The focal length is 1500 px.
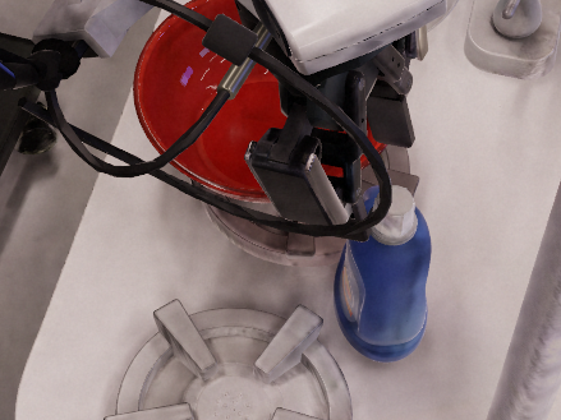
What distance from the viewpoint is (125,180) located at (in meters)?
0.929

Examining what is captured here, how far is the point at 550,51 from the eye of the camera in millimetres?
965

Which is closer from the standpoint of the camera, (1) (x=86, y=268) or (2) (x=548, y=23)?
(1) (x=86, y=268)

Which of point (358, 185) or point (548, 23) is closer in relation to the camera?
point (358, 185)

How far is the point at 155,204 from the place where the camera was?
3.017 ft

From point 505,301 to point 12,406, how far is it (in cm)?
57.8

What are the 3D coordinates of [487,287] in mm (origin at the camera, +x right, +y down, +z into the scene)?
(120, 45, 893)

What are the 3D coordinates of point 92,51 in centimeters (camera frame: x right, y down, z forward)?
(-8.2, -6.9, 64.9)

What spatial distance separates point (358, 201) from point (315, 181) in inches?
2.69

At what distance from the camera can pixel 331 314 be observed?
2.891ft

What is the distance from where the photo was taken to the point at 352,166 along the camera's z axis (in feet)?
2.319

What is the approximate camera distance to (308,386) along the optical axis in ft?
2.791

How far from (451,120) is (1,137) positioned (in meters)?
0.557

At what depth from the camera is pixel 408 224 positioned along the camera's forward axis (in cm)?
78.1

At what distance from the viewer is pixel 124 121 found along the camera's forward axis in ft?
3.127

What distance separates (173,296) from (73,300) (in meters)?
0.059
